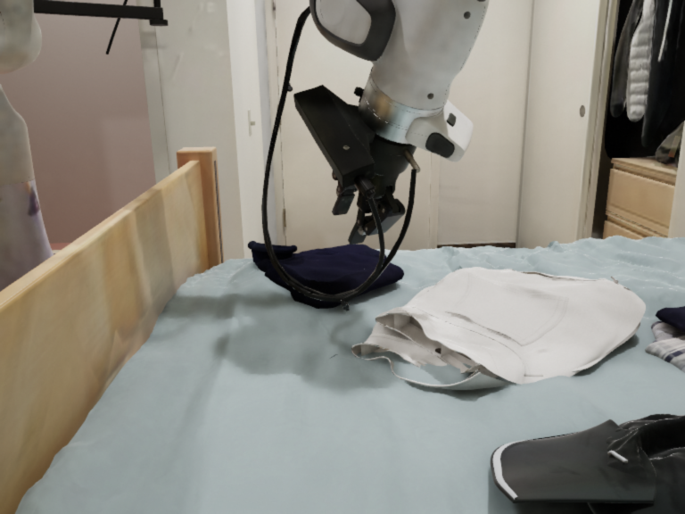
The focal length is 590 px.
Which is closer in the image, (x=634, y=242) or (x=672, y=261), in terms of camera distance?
(x=672, y=261)

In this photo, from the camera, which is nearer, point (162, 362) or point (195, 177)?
point (162, 362)

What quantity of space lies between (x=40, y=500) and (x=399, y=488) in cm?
25.4

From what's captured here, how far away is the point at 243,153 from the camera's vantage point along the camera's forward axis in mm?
2387

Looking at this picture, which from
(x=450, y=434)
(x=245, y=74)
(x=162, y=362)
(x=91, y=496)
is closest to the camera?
(x=91, y=496)

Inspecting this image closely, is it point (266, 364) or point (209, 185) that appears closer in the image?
point (266, 364)

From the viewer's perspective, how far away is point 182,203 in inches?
36.18

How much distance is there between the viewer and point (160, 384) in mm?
576

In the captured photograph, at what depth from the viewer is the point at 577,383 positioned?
0.635m

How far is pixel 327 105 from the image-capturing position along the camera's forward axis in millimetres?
639

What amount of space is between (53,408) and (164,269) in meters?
0.358

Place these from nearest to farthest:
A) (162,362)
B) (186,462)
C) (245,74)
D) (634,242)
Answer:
(186,462) → (162,362) → (634,242) → (245,74)

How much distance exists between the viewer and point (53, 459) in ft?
1.464

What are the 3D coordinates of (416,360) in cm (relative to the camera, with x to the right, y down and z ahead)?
(8.4, 11.7, 67.1)

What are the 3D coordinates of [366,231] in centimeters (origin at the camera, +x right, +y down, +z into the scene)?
(2.9, -3.2, 73.0)

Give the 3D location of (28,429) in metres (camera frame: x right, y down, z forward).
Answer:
(-0.219, 0.120, 0.410)

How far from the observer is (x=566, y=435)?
1.630 feet

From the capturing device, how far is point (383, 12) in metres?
0.559

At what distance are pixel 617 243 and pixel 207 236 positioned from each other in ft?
2.500

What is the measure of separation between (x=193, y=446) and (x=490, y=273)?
52.9 cm

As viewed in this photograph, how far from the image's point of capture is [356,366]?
0.646 m

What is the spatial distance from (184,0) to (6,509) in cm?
193.9

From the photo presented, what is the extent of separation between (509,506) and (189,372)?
0.355 metres
